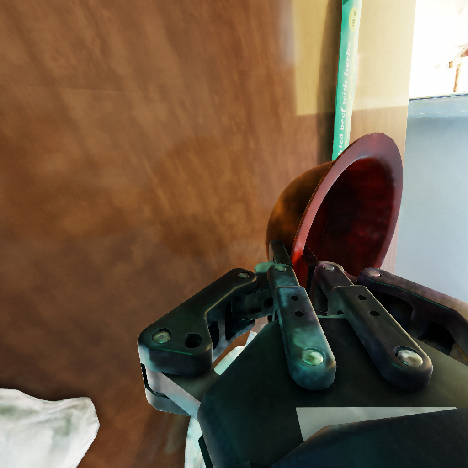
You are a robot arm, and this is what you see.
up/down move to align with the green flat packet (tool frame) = 11.2 cm up
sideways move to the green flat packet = 8.4 cm to the right
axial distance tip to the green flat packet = 14.8 cm
